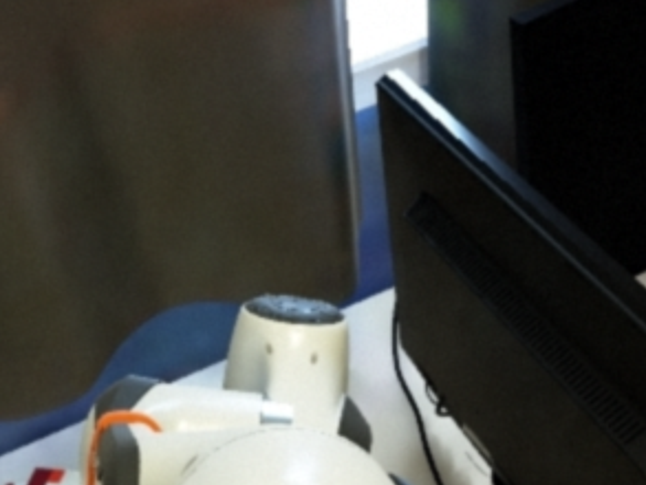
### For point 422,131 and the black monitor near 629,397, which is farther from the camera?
point 422,131

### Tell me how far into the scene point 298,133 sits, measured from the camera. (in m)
1.20 m

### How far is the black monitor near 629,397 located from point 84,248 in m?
0.57 m

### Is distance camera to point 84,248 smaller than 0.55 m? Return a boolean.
false

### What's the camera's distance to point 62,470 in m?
1.33 m

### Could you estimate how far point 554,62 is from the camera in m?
1.27 m

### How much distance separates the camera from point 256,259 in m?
1.30 m

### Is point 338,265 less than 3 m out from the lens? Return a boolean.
true

